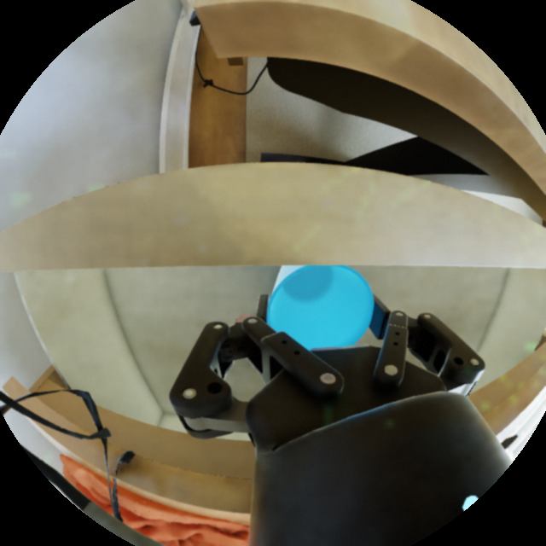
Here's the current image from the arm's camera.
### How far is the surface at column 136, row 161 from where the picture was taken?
40.8cm from the camera.

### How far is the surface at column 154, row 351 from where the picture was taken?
28.3cm from the camera.

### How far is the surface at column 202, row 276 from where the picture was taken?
24.0cm from the camera.

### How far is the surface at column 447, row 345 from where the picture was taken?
7.9cm from the camera.

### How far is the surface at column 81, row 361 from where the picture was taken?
17.3cm from the camera.

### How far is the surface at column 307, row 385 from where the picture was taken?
6.8cm from the camera.

